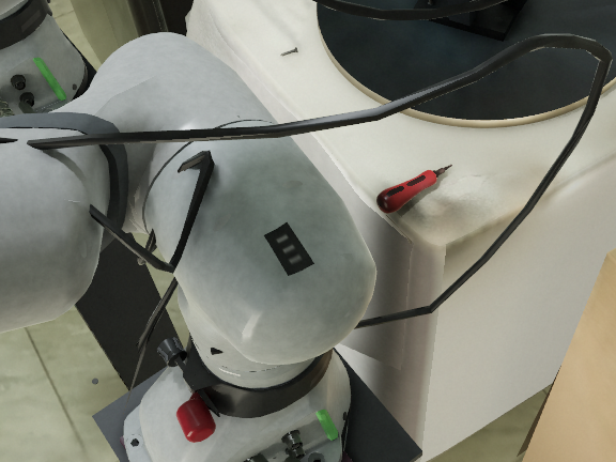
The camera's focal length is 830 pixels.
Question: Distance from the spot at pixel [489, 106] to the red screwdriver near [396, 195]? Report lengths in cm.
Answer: 17.9 cm

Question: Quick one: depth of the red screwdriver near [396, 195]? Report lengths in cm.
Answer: 93.3 cm

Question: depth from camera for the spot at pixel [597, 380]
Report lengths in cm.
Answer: 109.9 cm

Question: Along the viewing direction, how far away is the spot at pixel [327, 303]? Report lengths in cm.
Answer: 45.3 cm

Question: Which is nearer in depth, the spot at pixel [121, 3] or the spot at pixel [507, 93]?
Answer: the spot at pixel [507, 93]

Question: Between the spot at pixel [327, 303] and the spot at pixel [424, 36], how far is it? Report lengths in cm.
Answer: 70.9 cm

